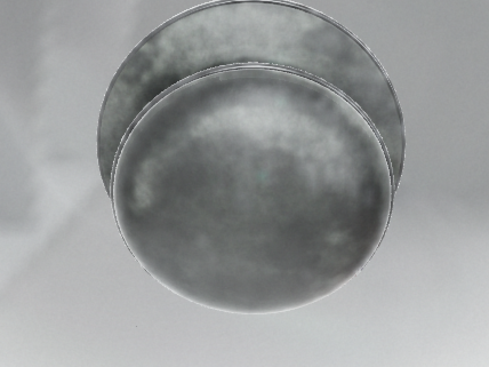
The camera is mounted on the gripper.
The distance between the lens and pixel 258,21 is 93 mm.
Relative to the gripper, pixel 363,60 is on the right.
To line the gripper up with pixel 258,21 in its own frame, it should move 6 mm to the right and 29 mm up.
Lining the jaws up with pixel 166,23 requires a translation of 10 mm to the left and 29 mm up.
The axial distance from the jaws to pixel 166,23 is 9 mm.
